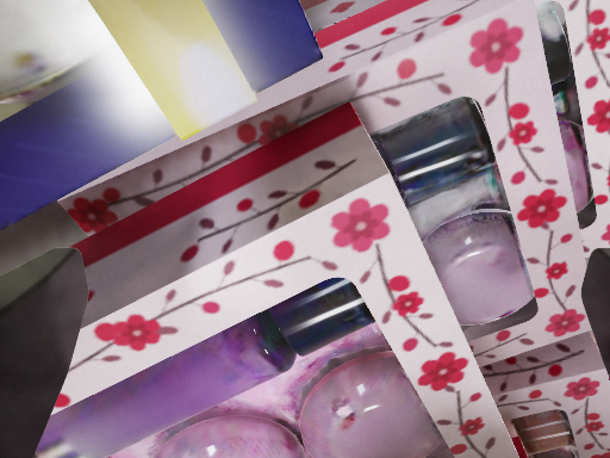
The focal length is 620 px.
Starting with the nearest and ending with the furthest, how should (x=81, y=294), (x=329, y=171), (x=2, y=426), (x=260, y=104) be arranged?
(x=2, y=426)
(x=81, y=294)
(x=329, y=171)
(x=260, y=104)

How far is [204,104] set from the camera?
0.139m

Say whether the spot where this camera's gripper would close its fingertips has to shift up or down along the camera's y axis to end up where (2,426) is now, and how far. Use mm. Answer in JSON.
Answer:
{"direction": "down", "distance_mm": 18}

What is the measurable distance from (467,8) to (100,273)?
13.8 cm

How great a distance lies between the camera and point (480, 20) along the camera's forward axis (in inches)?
7.35

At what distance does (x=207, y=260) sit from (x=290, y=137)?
5.2 centimetres

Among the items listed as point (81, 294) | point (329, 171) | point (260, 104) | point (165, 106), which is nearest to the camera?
point (81, 294)

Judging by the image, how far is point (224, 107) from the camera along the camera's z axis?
0.141 meters

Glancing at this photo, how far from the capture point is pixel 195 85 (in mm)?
136

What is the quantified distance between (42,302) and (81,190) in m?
0.130

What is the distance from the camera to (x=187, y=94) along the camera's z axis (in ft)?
0.450

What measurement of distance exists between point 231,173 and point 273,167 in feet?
0.052

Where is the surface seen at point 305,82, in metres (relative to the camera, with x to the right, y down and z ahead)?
(0.000, -0.047, 0.202)

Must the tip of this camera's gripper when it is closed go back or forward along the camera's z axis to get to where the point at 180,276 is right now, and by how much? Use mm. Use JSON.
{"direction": "forward", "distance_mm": 62}

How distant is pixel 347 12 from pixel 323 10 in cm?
1.7

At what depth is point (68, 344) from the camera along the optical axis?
0.330ft

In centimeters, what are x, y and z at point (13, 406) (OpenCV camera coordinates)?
(-4.0, 2.4, 8.6)

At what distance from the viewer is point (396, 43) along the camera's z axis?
0.642 ft

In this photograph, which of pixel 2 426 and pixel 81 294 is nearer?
pixel 2 426

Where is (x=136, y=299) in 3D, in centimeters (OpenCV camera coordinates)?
(-4.6, 2.0, 17.2)

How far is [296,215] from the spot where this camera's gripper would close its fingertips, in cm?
6.1

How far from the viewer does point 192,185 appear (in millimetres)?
203

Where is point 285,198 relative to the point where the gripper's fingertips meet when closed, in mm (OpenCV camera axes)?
(-11, -17, 67)

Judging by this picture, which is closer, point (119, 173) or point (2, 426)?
point (2, 426)

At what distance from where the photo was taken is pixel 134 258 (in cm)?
18.7

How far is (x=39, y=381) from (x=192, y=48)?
0.074m
